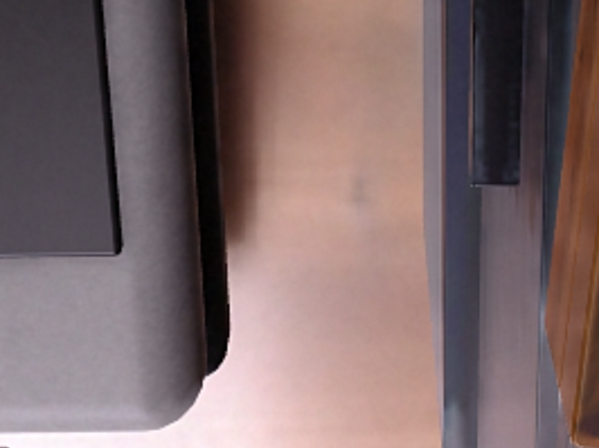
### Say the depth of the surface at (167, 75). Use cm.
84.8 cm

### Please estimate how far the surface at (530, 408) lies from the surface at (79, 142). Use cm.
49.8 cm

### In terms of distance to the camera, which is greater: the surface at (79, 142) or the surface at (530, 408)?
the surface at (79, 142)

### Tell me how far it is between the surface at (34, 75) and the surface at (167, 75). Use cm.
7.4 cm

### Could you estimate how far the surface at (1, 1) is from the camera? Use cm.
81.0 cm

